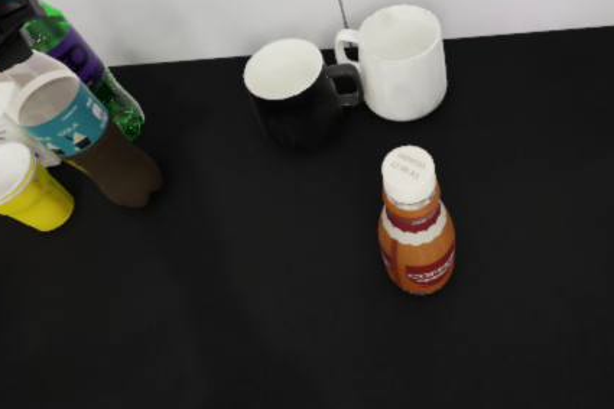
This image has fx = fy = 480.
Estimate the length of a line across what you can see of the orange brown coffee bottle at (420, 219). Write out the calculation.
Actual size ≈ 5.3 cm
Edges: (380, 219), (452, 219)
Size in pixels = 452 − 380 = 72 px
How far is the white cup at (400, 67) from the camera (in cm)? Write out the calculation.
Actual size ≈ 12.1 cm
Edges: (372, 13), (426, 114)
Size in pixels = √((426 − 372)² + (114 − 13)²) = 115 px
Depth = focal length × actual size / size in pixels = 480 × 12.1 / 115 = 50.5 cm
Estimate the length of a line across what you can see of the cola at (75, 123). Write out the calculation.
Actual size ≈ 6.1 cm
Edges: (49, 151), (98, 101)
Size in pixels = √((98 − 49)² + (151 − 101)²) = 70 px
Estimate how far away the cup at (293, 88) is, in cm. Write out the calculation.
Actual size ≈ 11.9 cm
Edges: (253, 55), (339, 126)
Size in pixels = √((339 − 253)² + (126 − 55)²) = 112 px
Depth = focal length × actual size / size in pixels = 480 × 11.9 / 112 = 51.0 cm
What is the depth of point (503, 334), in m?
0.385
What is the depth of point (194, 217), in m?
0.507
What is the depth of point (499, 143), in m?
0.484
